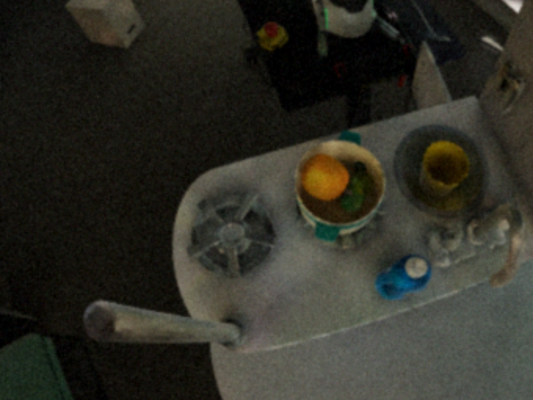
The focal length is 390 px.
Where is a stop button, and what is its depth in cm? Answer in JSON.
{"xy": [271, 38], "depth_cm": 107.1}
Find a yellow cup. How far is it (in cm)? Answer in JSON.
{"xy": [438, 163], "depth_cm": 61.0}
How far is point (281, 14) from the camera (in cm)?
117.8
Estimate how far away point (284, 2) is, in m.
1.20
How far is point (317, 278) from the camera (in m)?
0.54
